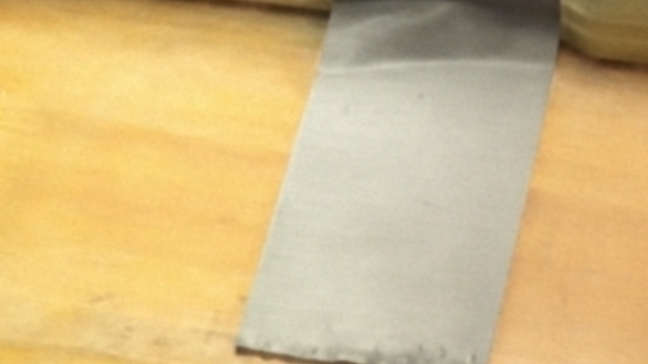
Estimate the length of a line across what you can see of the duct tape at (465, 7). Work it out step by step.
Physical span ~ 4.8 cm
Edges: (327, 27), (552, 78)
Span in the image = sqrt((552 - 327)**2 + (78 - 27)**2) = 231 px
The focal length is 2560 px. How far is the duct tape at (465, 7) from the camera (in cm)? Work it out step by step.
Distance from the camera = focal length * physical span / span in the image = 2560 * 4.8 / 231 = 53.2 cm
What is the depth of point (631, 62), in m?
0.524
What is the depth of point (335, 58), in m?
0.528
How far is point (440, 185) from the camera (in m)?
0.501
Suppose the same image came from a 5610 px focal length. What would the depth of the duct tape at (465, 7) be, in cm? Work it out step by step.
Distance from the camera = focal length * physical span / span in the image = 5610 * 4.8 / 231 = 116.6 cm
